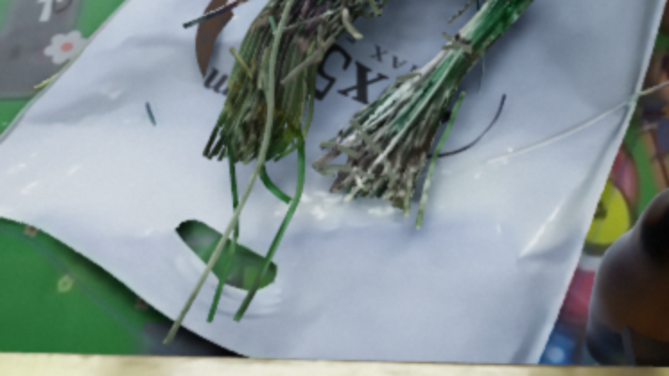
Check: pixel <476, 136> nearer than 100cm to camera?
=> yes
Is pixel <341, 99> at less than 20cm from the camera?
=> no
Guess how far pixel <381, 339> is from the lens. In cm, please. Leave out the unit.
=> 38.6
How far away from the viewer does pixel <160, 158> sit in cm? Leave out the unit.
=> 47.5
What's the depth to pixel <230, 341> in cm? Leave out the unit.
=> 39.2
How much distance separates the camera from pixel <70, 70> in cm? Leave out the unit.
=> 51.8
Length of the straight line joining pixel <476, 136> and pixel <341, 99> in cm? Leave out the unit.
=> 10.3
